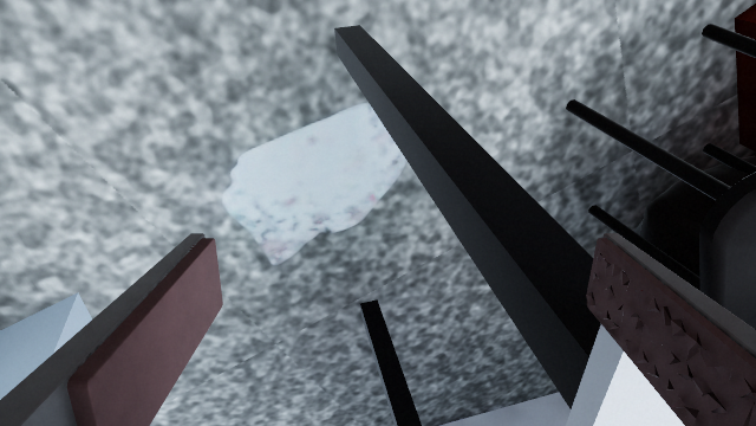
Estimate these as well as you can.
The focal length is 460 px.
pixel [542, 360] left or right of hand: Right.
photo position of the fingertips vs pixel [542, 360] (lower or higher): Higher.
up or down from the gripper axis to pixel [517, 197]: Down.
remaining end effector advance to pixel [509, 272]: 6.1 inches.
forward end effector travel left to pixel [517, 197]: 8.4 inches.
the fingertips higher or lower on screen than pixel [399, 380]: Higher.
